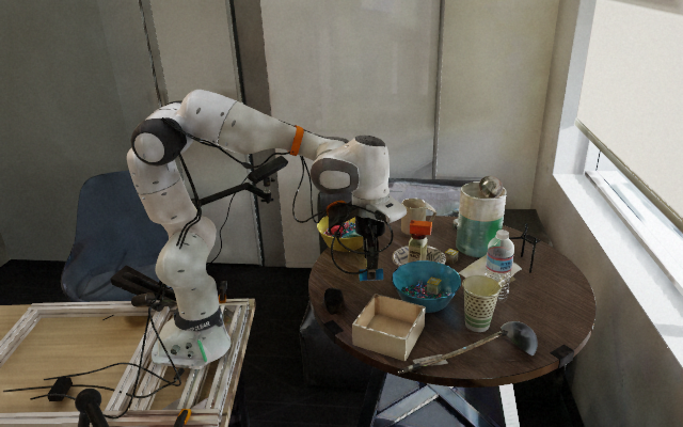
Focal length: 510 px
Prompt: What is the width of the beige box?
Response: The true width of the beige box is 15 cm.

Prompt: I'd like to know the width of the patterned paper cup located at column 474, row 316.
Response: The patterned paper cup located at column 474, row 316 has a width of 7 cm.

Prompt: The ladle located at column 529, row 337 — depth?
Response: The range from the camera to the ladle located at column 529, row 337 is 111 cm.

